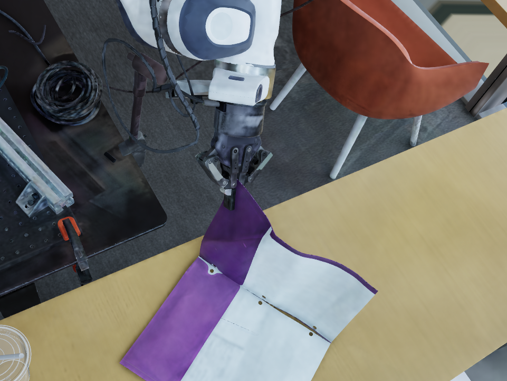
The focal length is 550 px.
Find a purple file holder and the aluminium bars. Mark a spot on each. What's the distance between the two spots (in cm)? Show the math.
Purple file holder: pixel (266, 362), depth ≈ 96.2 cm
Aluminium bars: pixel (59, 195), depth ≈ 99.4 cm
Difference across the image ≈ 47.8 cm
Depth difference = 99.4 − 96.2 = 3.2 cm
Total distance = √(difference across the image² + depth difference²) = √(47.8² + 3.2²) = 47.9 cm
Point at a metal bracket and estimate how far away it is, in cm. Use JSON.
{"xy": [33, 193], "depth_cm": 98.9}
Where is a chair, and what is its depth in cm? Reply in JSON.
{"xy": [369, 79], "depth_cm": 162.2}
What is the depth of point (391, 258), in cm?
112.0
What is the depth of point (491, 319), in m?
1.099
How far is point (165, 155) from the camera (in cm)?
200.5
